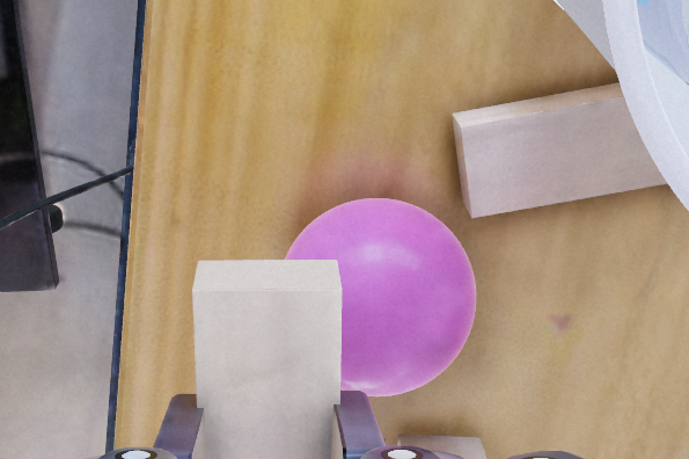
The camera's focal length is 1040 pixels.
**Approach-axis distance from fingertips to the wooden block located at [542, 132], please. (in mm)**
Close to 78 mm.

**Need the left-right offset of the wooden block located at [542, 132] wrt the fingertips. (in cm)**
6.7 cm to the right to line up with the wooden block located at [542, 132].

